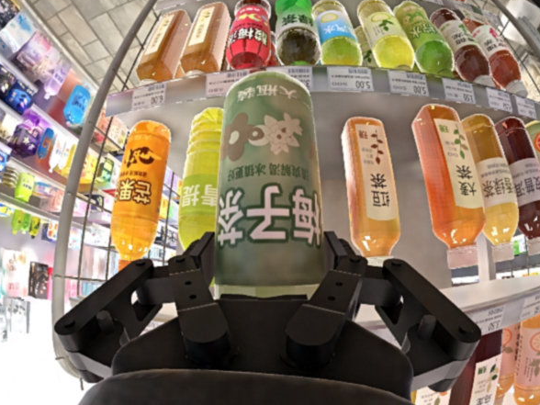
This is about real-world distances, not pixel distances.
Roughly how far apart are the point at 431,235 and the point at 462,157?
0.907ft

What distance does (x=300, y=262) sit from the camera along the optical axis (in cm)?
11.9

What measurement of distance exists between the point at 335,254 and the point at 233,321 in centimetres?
6.2

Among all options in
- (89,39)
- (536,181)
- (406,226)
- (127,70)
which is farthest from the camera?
(127,70)

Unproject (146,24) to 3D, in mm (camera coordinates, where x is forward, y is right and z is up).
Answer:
(1014, -655, 956)

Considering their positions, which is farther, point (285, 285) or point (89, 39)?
point (89, 39)

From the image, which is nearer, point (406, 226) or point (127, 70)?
point (406, 226)

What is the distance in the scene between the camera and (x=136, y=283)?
0.091m

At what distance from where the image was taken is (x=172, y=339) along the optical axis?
0.061 metres

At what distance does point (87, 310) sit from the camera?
6.6cm

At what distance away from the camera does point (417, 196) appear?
0.474 meters

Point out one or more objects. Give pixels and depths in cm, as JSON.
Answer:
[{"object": "orange bottle", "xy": [452, 210], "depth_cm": 21.5}, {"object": "yellow drink bottle", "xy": [385, 49], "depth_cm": 28.9}, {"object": "green tea bottle", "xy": [293, 39], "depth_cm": 28.3}]

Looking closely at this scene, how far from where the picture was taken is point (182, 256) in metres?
0.109

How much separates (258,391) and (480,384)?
0.349 metres

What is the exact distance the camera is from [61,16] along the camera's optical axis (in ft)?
2.573

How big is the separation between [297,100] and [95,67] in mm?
1790

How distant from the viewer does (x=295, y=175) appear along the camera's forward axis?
13.2 centimetres

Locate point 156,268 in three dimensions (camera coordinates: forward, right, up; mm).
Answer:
(110, -54, -31)
